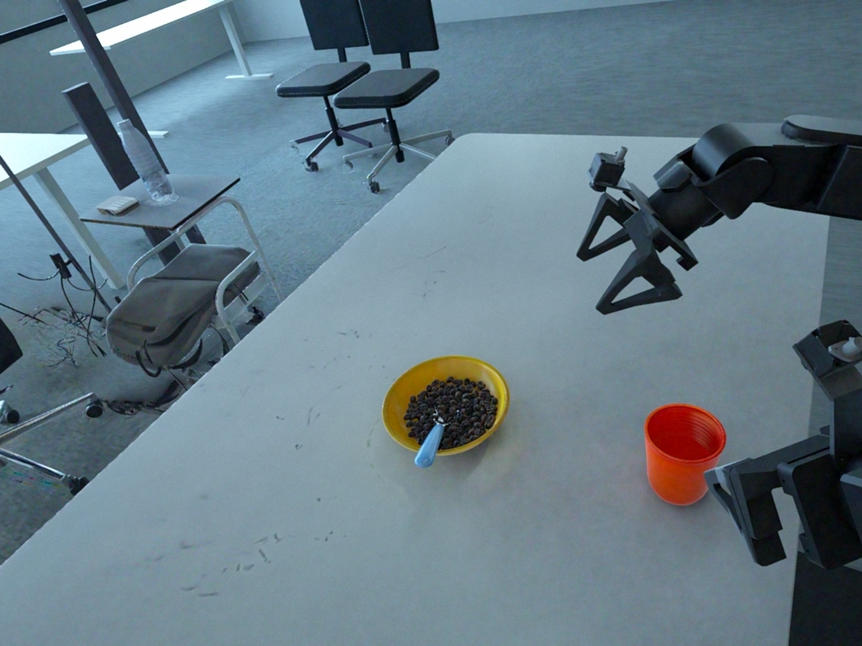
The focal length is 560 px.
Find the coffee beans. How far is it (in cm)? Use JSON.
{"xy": [422, 408], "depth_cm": 68.0}
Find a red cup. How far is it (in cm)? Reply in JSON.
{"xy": [681, 457], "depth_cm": 57.8}
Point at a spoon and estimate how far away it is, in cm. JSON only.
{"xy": [426, 451], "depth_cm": 58.7}
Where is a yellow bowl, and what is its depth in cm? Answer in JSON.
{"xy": [393, 425], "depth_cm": 65.6}
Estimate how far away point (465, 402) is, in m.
0.674
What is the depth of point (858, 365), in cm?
151.5
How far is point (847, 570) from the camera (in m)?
0.909
